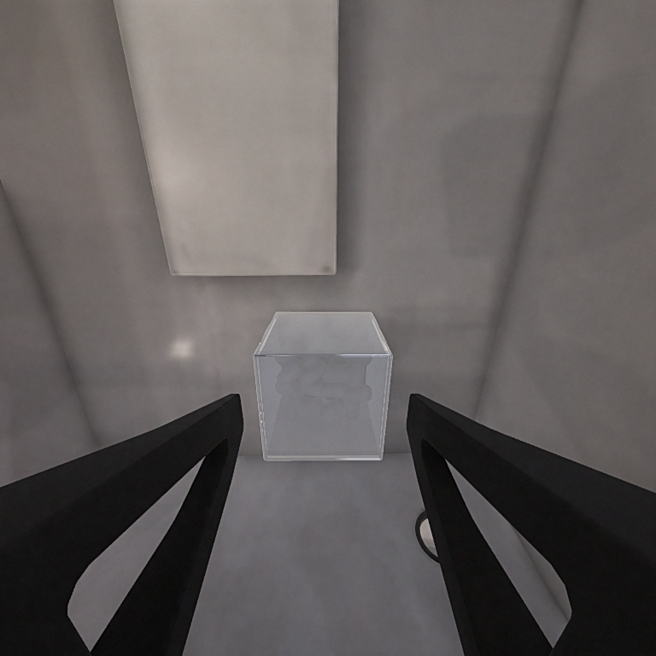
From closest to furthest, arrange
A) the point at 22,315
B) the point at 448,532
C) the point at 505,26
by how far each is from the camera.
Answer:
the point at 448,532
the point at 505,26
the point at 22,315

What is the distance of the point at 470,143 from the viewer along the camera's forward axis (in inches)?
4.02

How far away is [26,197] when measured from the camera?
108 millimetres

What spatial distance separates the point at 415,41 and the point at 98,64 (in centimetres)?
10.4

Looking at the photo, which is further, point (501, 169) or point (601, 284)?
point (501, 169)

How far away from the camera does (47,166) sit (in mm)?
105

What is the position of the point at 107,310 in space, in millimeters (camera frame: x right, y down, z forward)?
(-97, -8, 125)

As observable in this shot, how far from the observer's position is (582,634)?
0.033 metres

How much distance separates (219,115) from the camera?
0.077 m

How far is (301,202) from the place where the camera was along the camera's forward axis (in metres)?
0.086

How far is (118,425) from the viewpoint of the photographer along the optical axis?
0.484 feet

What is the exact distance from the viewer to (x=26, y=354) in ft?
0.378

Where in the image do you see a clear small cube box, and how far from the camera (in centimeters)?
[304,398], 9.2 centimeters

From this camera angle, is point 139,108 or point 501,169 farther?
point 501,169

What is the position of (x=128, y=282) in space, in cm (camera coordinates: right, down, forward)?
(-8.5, -1.9, 12.0)

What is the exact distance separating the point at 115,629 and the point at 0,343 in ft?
0.359

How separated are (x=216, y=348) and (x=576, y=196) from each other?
146 mm
